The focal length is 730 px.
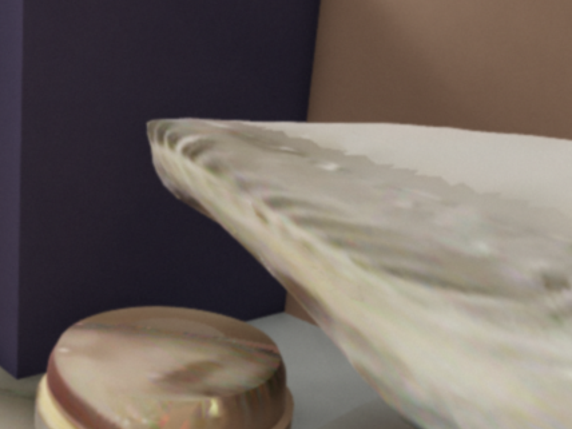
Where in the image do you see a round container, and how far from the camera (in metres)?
[126, 408], 0.319 metres

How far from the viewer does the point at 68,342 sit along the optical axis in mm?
365

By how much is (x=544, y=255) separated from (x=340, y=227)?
0.067 meters

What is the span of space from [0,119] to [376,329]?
0.250m

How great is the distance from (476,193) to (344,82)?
0.276 m

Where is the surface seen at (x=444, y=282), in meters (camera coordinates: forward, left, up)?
(0.237, -0.051, -0.022)

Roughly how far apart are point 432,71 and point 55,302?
27.3cm

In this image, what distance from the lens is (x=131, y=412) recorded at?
318 mm

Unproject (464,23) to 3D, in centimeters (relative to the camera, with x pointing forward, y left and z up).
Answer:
(45.1, -10.7, 11.6)

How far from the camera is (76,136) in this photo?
40.3cm

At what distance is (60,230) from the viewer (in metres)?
0.410

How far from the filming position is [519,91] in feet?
1.424

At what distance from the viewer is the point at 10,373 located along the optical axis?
0.417m

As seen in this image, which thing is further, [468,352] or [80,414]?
[80,414]

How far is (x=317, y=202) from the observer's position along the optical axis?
26.6 cm

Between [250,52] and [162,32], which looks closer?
[162,32]

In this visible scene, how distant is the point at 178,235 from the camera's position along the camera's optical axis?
1.556 ft

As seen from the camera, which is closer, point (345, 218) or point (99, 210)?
point (345, 218)
